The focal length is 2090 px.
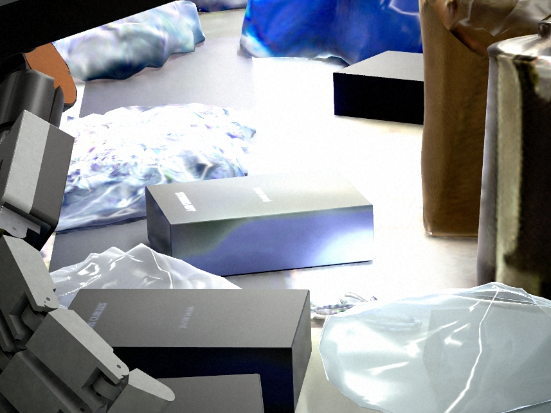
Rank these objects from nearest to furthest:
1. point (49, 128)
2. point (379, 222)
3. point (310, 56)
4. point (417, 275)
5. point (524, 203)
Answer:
point (49, 128)
point (524, 203)
point (417, 275)
point (379, 222)
point (310, 56)

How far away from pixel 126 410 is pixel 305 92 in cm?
119.1

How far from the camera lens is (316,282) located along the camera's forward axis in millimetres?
1690

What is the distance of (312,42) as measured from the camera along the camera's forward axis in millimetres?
2499

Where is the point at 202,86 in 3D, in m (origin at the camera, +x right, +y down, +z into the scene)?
(-0.084, -0.137, 2.386)

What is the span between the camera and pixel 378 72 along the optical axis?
7.249ft

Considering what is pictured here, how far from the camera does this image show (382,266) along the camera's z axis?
67.81 inches

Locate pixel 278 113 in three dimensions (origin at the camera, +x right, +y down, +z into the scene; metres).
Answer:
(0.003, -0.100, 2.250)

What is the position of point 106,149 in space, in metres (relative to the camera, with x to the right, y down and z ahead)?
(-0.158, -0.053, 1.957)

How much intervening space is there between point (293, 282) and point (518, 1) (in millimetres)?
310

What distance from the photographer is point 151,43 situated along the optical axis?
8.064ft

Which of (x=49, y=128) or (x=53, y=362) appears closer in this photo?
(x=53, y=362)

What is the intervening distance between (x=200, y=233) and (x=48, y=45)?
251 mm

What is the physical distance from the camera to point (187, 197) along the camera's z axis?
175.9 cm

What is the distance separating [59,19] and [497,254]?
3.528 feet

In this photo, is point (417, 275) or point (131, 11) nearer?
point (131, 11)

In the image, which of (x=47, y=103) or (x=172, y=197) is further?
(x=172, y=197)

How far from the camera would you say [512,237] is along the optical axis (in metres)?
1.589

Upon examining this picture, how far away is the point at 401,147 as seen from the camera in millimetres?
2092

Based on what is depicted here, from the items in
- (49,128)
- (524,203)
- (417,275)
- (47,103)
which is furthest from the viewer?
(417,275)

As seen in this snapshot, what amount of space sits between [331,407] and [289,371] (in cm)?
4.7

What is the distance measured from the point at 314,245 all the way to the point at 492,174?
188 millimetres

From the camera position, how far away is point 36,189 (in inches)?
49.73
